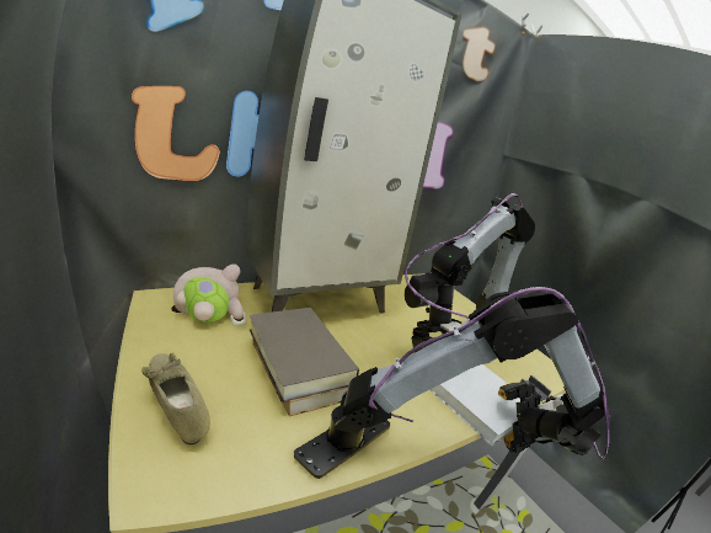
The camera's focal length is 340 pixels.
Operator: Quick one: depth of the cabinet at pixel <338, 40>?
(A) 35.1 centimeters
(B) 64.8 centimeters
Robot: (B)
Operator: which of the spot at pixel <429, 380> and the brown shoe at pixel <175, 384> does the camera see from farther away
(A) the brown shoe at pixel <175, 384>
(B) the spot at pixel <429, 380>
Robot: (A)
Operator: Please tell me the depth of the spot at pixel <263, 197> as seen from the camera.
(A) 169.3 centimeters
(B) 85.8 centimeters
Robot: (B)
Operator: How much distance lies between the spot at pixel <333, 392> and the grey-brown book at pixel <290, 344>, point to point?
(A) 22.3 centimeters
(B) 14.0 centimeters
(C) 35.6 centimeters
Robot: (B)
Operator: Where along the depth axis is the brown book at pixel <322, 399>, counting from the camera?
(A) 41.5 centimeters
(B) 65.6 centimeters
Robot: (B)
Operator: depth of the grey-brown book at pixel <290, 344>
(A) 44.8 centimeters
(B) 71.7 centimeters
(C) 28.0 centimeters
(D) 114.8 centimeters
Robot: (B)
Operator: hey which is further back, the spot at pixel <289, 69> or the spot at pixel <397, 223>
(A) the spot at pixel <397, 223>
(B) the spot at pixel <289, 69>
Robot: (A)
